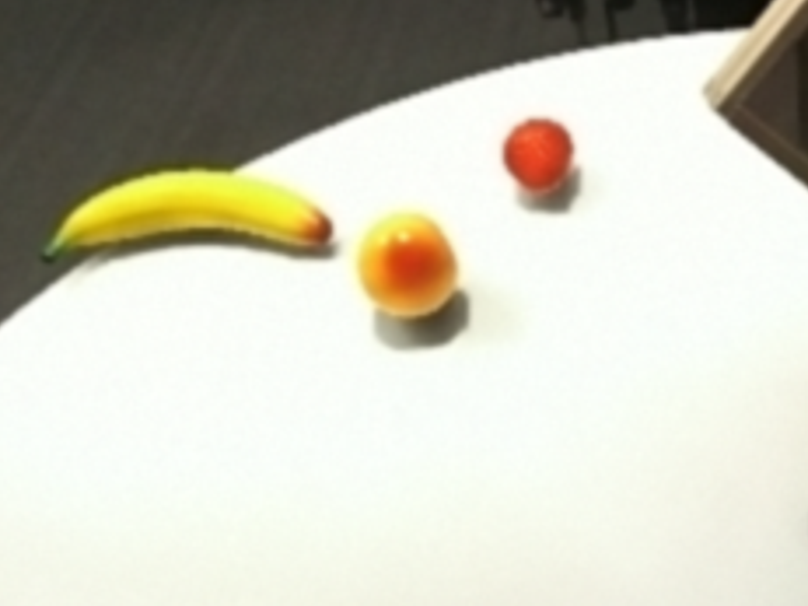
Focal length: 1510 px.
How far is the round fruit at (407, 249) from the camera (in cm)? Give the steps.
Real span ~ 5.6 cm
Opposite edges: (407, 214), (407, 314)
Span in the image = 314 - 214 = 100 px
Depth = focal length * real span / span in the image = 1510 * 5.6 / 100 = 84.6 cm
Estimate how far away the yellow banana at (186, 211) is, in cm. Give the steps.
Real span ~ 15.9 cm
Opposite edges: (70, 219), (314, 204)
Span in the image = sqrt((314 - 70)**2 + (219 - 204)**2) = 244 px
Depth = focal length * real span / span in the image = 1510 * 15.9 / 244 = 98.4 cm
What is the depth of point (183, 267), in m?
0.941
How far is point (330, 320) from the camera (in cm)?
88.5
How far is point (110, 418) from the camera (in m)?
0.849
